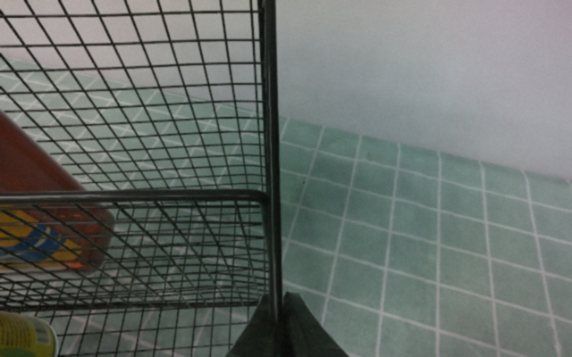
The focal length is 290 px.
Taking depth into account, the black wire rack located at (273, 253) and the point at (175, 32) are 317 mm apart.
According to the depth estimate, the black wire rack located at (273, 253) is 88 mm from the camera.
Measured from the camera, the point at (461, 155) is 347 mm away.
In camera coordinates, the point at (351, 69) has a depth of 295 mm.
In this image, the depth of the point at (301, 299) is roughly 101 mm.
